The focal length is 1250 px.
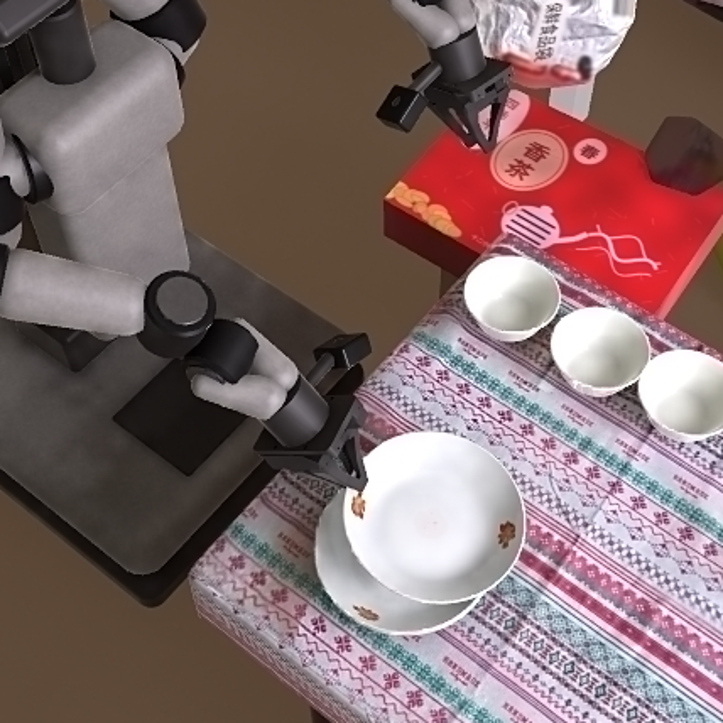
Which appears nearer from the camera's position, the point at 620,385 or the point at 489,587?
the point at 489,587

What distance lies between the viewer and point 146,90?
134.8 centimetres

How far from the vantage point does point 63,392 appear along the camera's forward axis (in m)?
1.808

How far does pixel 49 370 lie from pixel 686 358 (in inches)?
36.86

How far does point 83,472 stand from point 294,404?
2.272ft

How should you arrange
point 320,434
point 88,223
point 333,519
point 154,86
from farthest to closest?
point 88,223
point 154,86
point 333,519
point 320,434

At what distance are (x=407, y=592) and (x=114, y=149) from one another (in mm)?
572

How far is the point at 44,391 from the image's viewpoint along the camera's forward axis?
1810mm

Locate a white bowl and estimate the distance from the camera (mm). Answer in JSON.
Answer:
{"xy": [492, 296], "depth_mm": 1438}

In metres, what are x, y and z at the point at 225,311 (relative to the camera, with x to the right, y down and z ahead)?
(-0.204, -0.075, 1.883)

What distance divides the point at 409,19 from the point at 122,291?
449 mm

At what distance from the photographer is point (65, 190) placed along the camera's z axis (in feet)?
4.395

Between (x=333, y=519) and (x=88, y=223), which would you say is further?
(x=88, y=223)

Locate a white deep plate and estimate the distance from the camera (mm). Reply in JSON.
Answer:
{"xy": [458, 499], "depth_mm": 1254}

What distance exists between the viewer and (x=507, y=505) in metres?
1.238

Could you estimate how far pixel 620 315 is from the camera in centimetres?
137.1

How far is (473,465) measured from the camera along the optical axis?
1259 mm

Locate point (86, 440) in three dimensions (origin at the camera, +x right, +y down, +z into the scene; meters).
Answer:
(-0.384, 0.110, 1.764)

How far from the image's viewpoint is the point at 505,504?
124.0cm
